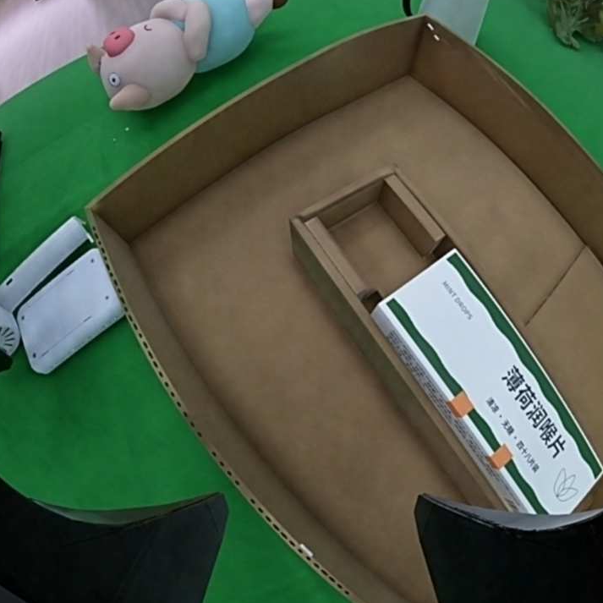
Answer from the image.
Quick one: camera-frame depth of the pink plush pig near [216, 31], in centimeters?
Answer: The depth is 26.6 centimeters.
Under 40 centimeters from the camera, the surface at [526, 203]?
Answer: yes
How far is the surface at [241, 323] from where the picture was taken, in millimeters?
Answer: It's 246 millimeters away.
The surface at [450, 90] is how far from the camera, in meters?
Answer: I'd estimate 0.283 meters.
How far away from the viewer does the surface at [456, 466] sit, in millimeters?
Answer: Roughly 180 millimeters.
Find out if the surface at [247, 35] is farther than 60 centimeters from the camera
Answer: no
